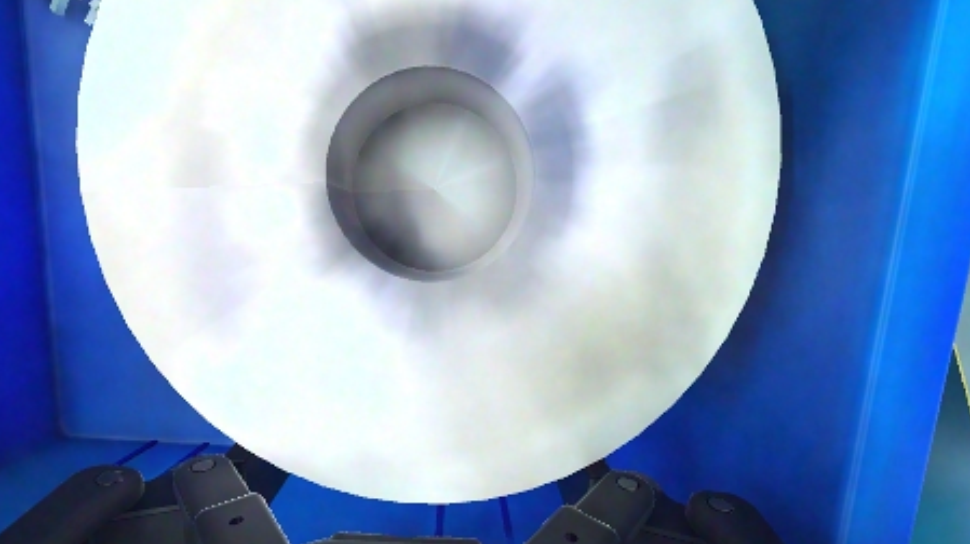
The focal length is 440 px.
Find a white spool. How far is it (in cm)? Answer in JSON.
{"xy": [443, 111], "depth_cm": 12.1}
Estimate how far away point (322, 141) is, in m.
0.103
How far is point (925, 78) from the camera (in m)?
0.079
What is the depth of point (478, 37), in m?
0.100
